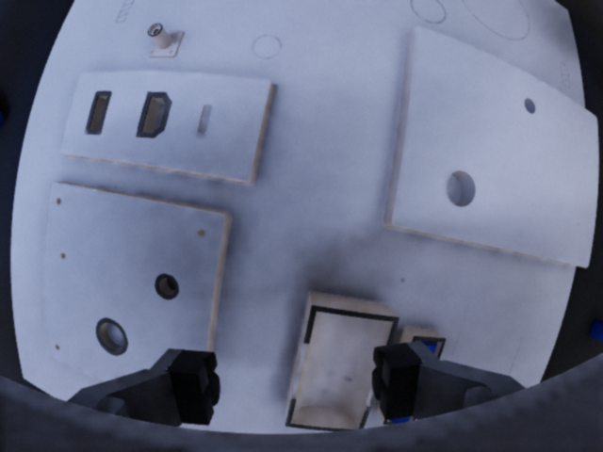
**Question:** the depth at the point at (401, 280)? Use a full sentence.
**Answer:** In camera coordinates, the point at (401, 280) has a depth of 141 mm.

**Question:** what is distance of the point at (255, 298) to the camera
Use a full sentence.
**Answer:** Looking through the camera, the point at (255, 298) is about 140 mm away.

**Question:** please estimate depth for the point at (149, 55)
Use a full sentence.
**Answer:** The point at (149, 55) lies at roughly 132 mm from the camera.

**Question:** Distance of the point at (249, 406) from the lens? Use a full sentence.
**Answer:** The camera sees the point at (249, 406) at a depth of 143 mm.

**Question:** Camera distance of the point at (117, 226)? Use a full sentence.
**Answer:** Judging by eye, the point at (117, 226) is 129 mm from the camera.

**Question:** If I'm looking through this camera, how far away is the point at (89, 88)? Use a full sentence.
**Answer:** The point at (89, 88) appears at a camera distance of 125 mm.

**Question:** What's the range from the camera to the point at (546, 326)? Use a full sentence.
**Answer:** The estimated depth of the point at (546, 326) from the camera is 145 mm.

